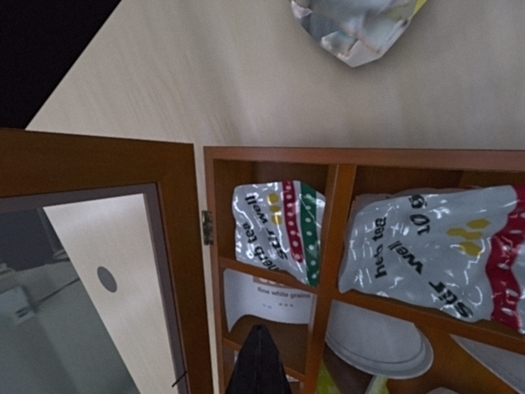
In this camera frame, the fingers aim at the spot at (478,69) once they move up.
With respect to the fingers, the spot at (478,69) is located on the right.
Aiming the tool tip at the spot at (435,338) without moving forward requires 4.7 inches right and 1.1 inches down.
The sideways correction needed to align the end effector with the spot at (198,373) is 1.7 inches left.
The up/down offset of the spot at (198,373) from the tool axis, in the gripper frame, is 2.1 inches down.
